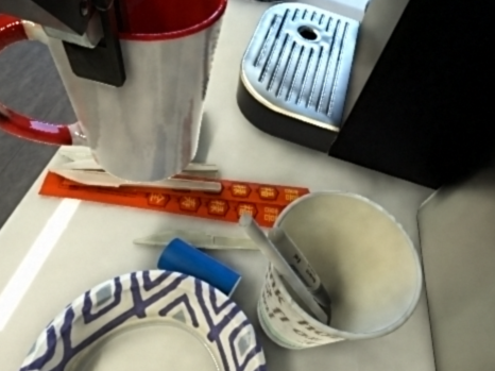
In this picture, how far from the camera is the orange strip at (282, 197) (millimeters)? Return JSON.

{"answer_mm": 338}

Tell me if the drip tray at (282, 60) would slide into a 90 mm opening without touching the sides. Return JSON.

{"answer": false}

